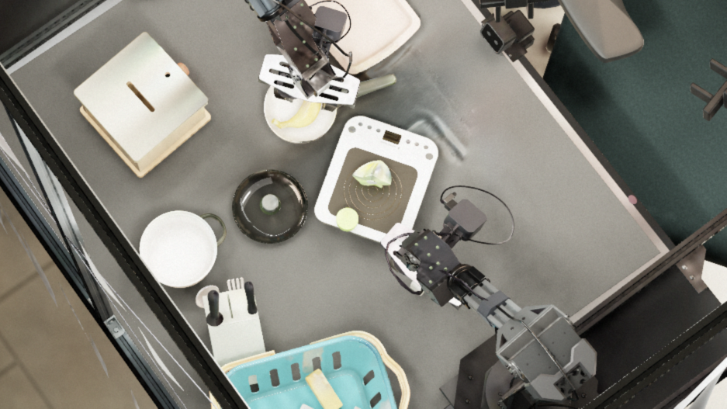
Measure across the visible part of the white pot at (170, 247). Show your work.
Real size ≈ 11.7 cm
Edges: (139, 245), (217, 252)
Size in pixels = √((217 − 139)² + (252 − 245)²) = 78 px
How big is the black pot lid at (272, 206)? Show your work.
Real size ≈ 11.5 cm
Edges: (231, 206), (307, 206)
Size in pixels = 307 − 231 = 76 px
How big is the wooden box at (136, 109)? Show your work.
Real size ≈ 17.2 cm
Edges: (103, 138), (186, 67)
Size in pixels = √((186 − 103)² + (138 − 67)²) = 109 px
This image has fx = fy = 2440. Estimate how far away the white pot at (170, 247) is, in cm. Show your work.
Depth = focal length × real size / size in pixels = 2440 × 11.7 / 78 = 366.0 cm
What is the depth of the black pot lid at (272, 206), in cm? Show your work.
Depth = focal length × real size / size in pixels = 2440 × 11.5 / 76 = 369.2 cm
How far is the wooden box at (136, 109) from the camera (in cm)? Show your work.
Depth = focal length × real size / size in pixels = 2440 × 17.2 / 109 = 385.0 cm
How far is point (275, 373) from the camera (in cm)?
365.4
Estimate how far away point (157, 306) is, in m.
2.384
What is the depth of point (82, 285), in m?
3.689
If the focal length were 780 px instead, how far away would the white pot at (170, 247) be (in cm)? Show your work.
Depth = focal length × real size / size in pixels = 780 × 11.7 / 78 = 117.0 cm
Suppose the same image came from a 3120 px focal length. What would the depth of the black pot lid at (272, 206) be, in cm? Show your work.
Depth = focal length × real size / size in pixels = 3120 × 11.5 / 76 = 472.1 cm
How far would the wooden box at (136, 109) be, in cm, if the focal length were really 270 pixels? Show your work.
Depth = focal length × real size / size in pixels = 270 × 17.2 / 109 = 42.6 cm
